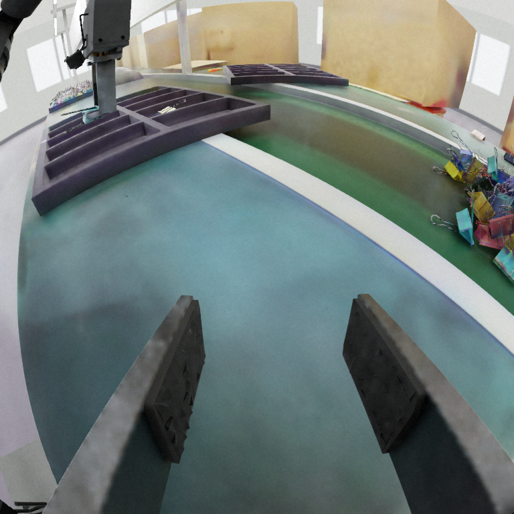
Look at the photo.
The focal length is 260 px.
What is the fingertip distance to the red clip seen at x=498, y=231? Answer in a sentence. Measured at the fingertips, my distance to the red clip seen at x=498, y=231 is 31.4 cm.
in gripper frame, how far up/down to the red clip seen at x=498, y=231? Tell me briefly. Move 1.2 cm up.
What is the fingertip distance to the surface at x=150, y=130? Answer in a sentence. Measured at the fingertips, my distance to the surface at x=150, y=130 is 40.4 cm.
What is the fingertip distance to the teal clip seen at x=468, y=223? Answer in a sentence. Measured at the fingertips, my distance to the teal clip seen at x=468, y=223 is 28.7 cm.
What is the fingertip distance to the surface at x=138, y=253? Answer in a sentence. Measured at the fingertips, my distance to the surface at x=138, y=253 is 15.9 cm.
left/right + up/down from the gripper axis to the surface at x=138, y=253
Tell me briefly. Shift 10.5 cm left and 1.1 cm down.
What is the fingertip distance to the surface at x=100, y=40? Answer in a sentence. Measured at the fingertips, my distance to the surface at x=100, y=40 is 33.0 cm.
